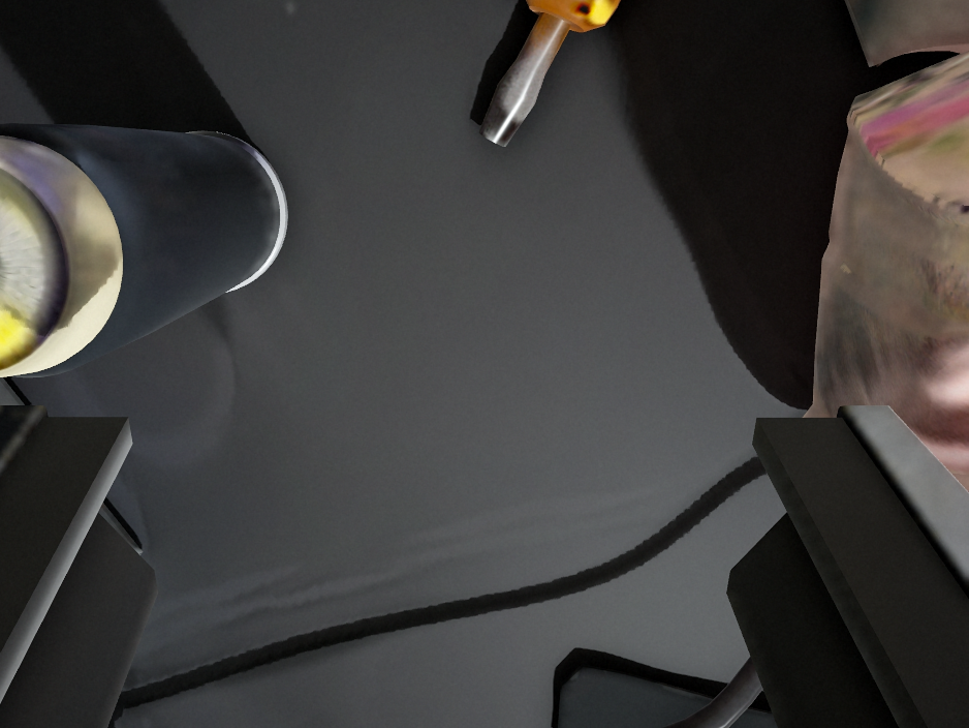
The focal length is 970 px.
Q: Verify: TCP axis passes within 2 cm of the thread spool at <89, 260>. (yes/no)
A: no
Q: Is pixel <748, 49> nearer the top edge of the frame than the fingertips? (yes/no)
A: Yes.
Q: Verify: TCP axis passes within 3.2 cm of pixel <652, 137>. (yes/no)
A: no
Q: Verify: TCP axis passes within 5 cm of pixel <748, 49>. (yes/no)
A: no
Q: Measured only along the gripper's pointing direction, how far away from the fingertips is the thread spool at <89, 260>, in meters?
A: Close to 0.039 m.
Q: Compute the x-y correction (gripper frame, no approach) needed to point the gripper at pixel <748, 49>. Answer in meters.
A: It's 0.071 m to the right and 0.012 m up in the gripper's frame.
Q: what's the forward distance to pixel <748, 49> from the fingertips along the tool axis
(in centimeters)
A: Pixel <748, 49>: 15.3 cm.
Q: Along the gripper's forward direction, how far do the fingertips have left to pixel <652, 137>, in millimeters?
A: 148 mm more.
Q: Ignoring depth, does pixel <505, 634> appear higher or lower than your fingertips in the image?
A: In the image, pixel <505, 634> appears lower than the fingertips.
